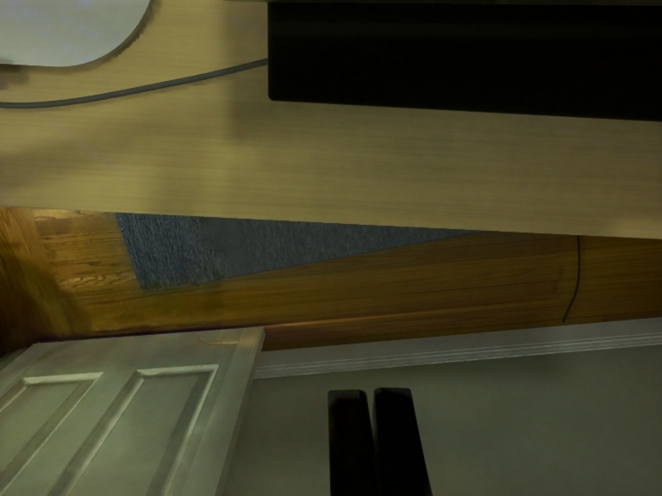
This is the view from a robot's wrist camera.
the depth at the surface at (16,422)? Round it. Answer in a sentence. From where the picture was taken, the surface at (16,422) is about 40 inches away.
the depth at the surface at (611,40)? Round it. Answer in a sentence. From where the picture was taken, the surface at (611,40) is about 10 inches away.
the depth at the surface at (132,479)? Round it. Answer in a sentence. From where the picture was taken, the surface at (132,479) is about 32 inches away.
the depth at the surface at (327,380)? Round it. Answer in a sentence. From where the picture was taken, the surface at (327,380) is about 50 inches away.
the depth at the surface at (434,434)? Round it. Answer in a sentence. From where the picture was taken, the surface at (434,434) is about 40 inches away.
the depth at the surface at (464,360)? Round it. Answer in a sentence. From where the picture was taken, the surface at (464,360) is about 51 inches away.
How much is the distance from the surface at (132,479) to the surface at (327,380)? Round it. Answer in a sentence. Taking depth into account, the surface at (132,479) and the surface at (327,380) are 23 inches apart.
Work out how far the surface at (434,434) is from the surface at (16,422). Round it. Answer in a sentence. In the real scene, the surface at (434,434) and the surface at (16,422) are separated by 42 inches, point to point.
